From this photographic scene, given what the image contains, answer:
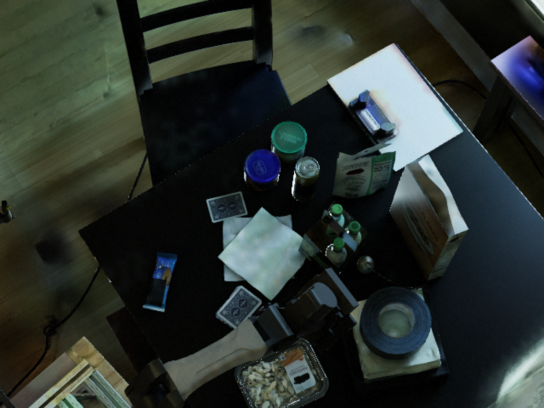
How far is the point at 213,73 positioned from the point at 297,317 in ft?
4.04

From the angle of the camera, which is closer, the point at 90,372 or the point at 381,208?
the point at 90,372

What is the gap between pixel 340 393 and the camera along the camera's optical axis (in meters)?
2.33

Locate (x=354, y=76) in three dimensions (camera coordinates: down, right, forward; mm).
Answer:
(-326, 211, 2642)

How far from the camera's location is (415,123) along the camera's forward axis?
2597 millimetres

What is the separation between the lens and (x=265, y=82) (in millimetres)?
2957

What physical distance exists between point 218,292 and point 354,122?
0.56m

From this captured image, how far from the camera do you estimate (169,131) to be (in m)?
2.89

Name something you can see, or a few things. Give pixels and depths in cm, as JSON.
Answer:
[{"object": "tape roll", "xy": [410, 346], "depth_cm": 224.8}, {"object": "bench", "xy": [521, 59], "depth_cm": 302.3}, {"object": "black box", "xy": [346, 339], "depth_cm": 234.6}, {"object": "blue snack bar", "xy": [158, 274], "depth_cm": 241.4}]

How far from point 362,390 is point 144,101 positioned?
109.6 cm

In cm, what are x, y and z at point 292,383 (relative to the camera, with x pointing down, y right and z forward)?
(39.4, 4.6, 227.0)

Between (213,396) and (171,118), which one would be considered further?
(171,118)

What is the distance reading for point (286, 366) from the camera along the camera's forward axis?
7.492 feet

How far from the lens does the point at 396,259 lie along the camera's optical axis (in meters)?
2.46

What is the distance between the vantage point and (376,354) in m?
2.28

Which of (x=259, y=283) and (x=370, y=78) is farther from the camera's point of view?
(x=370, y=78)

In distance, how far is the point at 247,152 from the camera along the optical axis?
2558mm

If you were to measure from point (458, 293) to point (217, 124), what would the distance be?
0.87 metres
